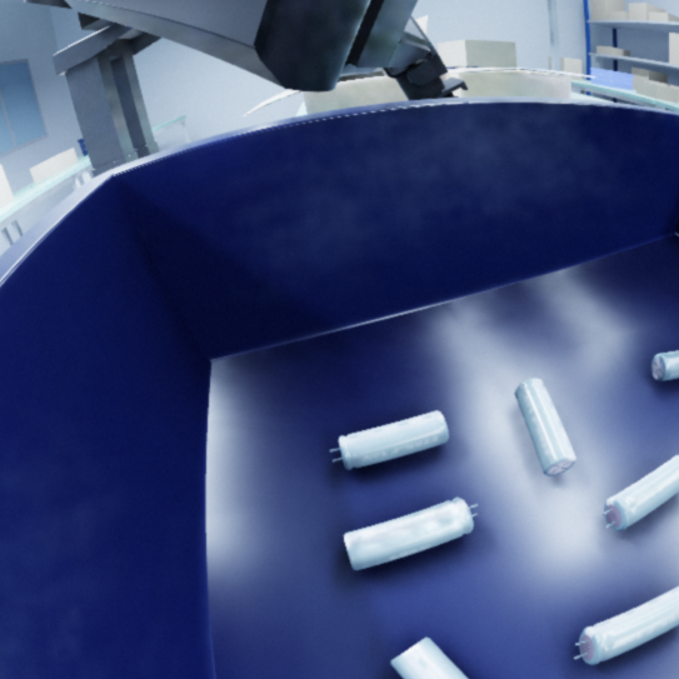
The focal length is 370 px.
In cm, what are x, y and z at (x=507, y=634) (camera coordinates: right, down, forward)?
(5.2, 9.4, 8.3)

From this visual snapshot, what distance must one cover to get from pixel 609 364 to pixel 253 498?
0.176 metres

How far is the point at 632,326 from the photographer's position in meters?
0.167

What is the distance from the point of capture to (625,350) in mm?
157

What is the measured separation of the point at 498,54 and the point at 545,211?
5.374ft

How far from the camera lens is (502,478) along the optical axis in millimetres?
126

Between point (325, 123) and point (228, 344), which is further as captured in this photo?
point (228, 344)

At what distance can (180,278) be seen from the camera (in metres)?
0.164

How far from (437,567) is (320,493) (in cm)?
5.1

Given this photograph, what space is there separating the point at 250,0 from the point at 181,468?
211 millimetres

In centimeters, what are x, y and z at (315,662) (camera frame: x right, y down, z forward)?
(-0.7, 10.2, 8.6)

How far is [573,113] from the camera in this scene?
14.6cm

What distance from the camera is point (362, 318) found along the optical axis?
206 millimetres

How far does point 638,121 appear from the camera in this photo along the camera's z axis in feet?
0.505

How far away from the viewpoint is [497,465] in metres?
0.131

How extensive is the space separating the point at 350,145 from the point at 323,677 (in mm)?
195

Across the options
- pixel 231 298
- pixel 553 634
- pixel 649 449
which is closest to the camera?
pixel 553 634

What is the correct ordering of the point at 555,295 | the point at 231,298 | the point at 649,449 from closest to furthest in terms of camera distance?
the point at 649,449 → the point at 231,298 → the point at 555,295

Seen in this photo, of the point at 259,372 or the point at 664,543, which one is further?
the point at 259,372

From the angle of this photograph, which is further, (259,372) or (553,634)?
(259,372)

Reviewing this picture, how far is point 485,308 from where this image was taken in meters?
0.201

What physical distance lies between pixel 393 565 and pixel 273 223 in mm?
145

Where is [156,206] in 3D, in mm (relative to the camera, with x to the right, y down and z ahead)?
(-78, -55, 139)
